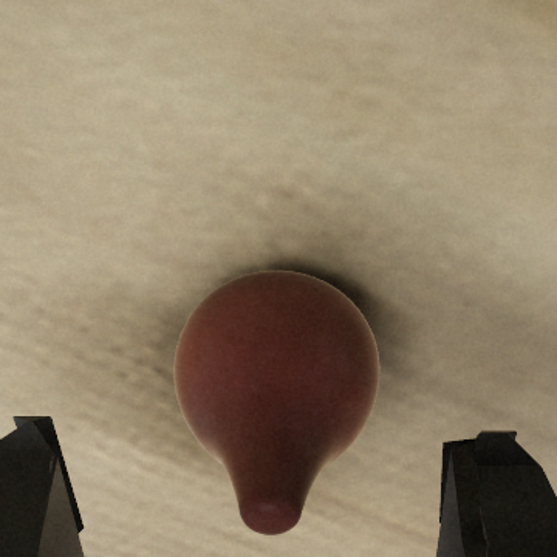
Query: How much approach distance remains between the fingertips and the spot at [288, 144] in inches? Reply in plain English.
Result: The along-axis distance from the fingertips to the spot at [288, 144] works out to 1.3 in.
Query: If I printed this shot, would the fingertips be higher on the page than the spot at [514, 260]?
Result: No.
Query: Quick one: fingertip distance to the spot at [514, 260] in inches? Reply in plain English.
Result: The spot at [514, 260] is located 2.1 in from the end effector's fingertips.
